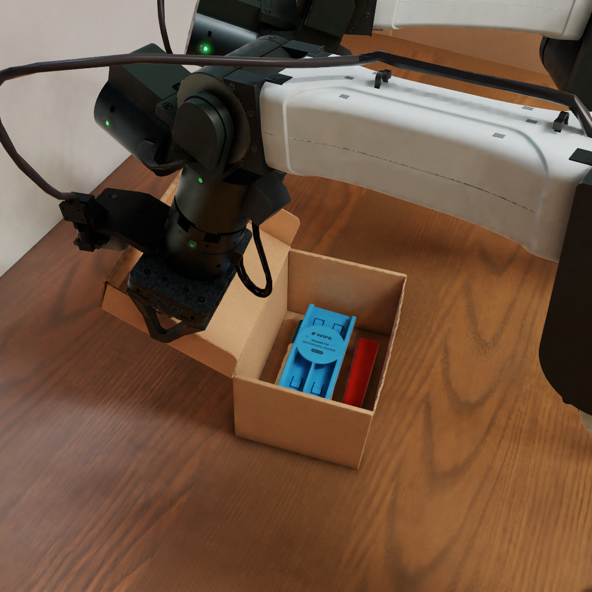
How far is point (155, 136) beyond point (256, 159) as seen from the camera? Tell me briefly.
62 mm, approximately.
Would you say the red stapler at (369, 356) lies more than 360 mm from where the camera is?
yes
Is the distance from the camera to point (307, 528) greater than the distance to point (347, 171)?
yes
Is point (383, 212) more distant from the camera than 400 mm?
yes
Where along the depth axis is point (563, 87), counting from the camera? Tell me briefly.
About 621 mm.
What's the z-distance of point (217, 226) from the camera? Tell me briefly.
I'd say 484 mm.
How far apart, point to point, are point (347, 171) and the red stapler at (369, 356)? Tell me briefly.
Around 399 mm, point to point.
